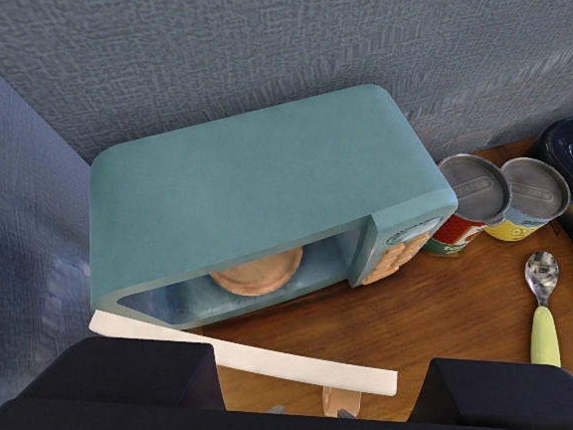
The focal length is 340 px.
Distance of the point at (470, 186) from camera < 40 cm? yep
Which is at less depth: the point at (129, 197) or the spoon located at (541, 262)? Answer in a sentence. Looking at the point at (129, 197) and the spoon located at (541, 262), the camera sits closer to the point at (129, 197).
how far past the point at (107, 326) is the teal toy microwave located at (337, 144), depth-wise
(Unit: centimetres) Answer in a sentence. With the point at (107, 326) set to zero depth, the teal toy microwave located at (337, 144) sits at 4.0 cm.
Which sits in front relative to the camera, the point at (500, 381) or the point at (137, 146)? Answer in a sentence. Of the two, the point at (500, 381) and the point at (137, 146), the one nearest the camera is the point at (500, 381).
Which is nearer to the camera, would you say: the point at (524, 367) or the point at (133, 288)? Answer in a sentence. Between the point at (133, 288) and the point at (524, 367), the nearer to the camera turns out to be the point at (524, 367).
